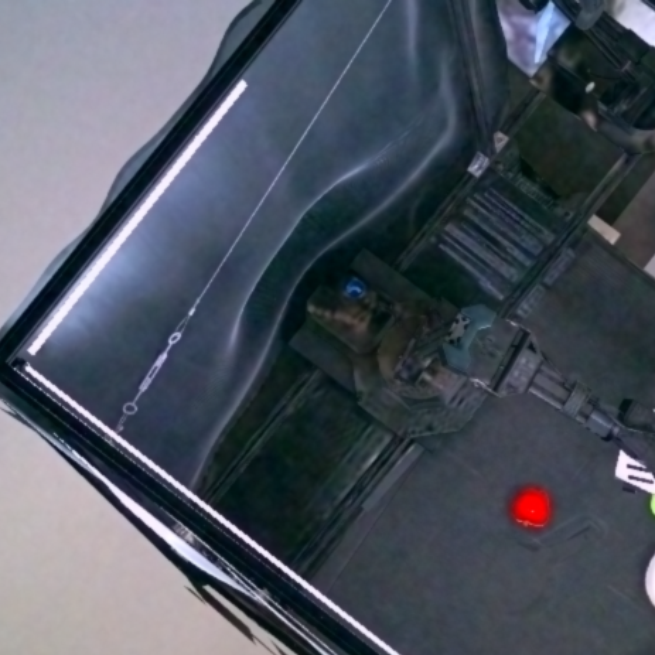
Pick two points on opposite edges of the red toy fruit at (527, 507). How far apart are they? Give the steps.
Physical size: about 5.1 cm
Opposite edges: (513, 507), (548, 507)
Size in pixels = 548 - 513 = 35 px
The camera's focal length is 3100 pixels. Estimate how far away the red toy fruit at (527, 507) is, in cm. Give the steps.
Distance = focal length * physical size / size in pixels = 3100 * 5.1 / 35 = 451.7 cm
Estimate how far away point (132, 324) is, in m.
3.735
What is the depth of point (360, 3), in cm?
366.8
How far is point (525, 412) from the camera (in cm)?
459.1
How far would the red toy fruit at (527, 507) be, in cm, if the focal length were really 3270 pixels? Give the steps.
Distance = focal length * physical size / size in pixels = 3270 * 5.1 / 35 = 476.5 cm
